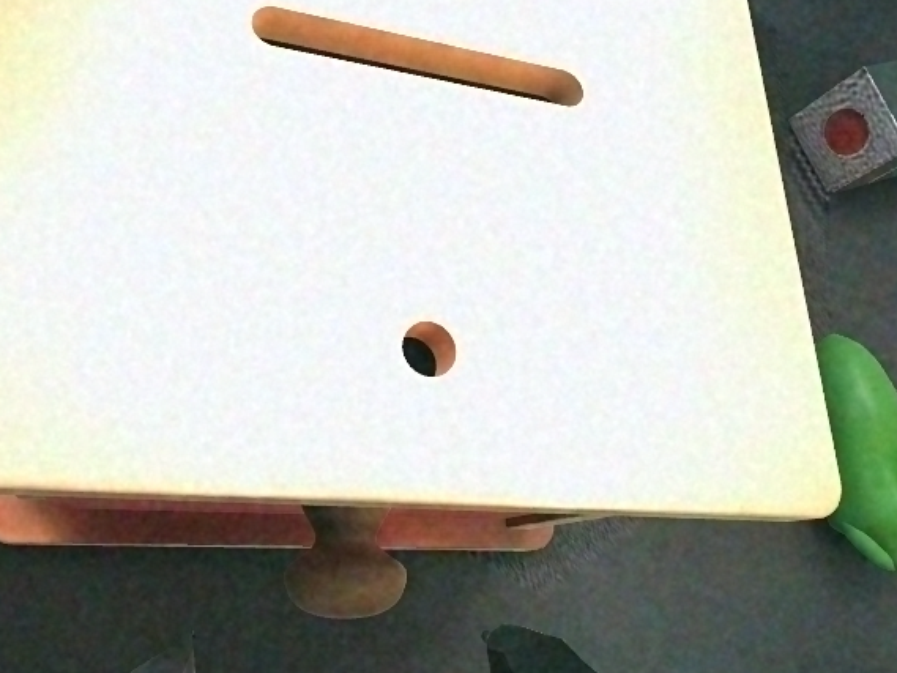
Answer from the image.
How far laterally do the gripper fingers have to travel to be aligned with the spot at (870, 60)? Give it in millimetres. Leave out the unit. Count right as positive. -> 228
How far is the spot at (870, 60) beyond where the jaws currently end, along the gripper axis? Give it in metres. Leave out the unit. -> 0.255
